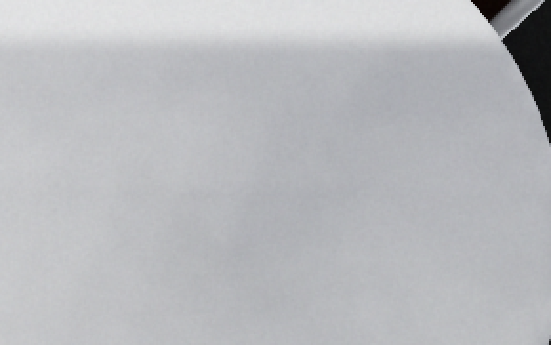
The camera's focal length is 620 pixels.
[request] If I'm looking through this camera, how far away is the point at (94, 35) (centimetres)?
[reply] It's roughly 3.3 centimetres from the lens.
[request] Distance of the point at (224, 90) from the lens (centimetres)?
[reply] Approximately 3.4 centimetres.
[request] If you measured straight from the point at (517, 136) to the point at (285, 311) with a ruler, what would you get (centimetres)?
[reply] roughly 1.5 centimetres
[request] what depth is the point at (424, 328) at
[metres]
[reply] Maybe 0.031 metres.
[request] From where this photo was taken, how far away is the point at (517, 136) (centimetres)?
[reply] 3.6 centimetres or so.
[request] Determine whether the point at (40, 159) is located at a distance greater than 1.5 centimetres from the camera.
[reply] yes
